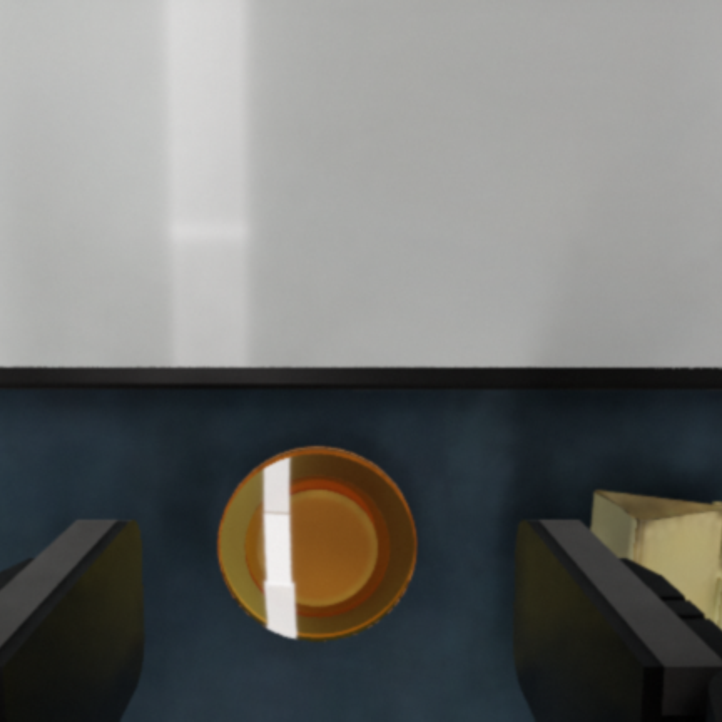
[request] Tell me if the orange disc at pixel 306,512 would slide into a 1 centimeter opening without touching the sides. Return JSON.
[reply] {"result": false}
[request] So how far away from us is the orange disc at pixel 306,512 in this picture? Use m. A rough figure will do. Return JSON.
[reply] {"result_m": 0.11}
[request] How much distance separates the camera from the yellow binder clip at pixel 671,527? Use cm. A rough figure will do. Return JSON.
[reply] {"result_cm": 10}
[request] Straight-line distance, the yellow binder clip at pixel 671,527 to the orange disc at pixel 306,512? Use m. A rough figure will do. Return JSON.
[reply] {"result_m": 0.05}
